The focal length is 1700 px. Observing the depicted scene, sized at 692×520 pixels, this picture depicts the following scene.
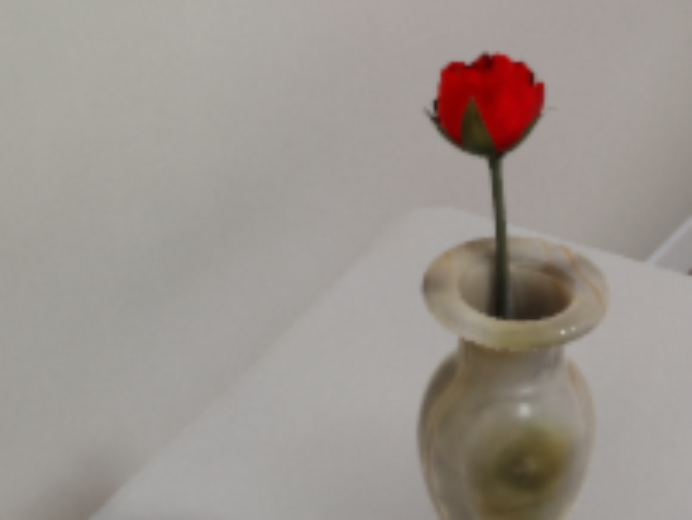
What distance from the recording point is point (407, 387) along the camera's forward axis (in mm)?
931

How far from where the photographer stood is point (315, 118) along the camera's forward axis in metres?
1.501

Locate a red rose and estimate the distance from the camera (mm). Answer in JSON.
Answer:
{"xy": [487, 122], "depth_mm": 643}

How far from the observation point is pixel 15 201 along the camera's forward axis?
47.95 inches

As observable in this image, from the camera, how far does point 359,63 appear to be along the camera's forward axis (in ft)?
5.032

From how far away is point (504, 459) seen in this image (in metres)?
0.659

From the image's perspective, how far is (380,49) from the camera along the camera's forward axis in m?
1.555

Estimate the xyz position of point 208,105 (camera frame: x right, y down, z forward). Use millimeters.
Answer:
(-106, -121, 1367)

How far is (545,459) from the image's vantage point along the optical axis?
66.1 cm

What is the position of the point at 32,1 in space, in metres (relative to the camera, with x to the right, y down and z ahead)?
(-0.205, -0.170, 1.172)

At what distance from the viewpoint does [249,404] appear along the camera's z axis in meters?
0.920
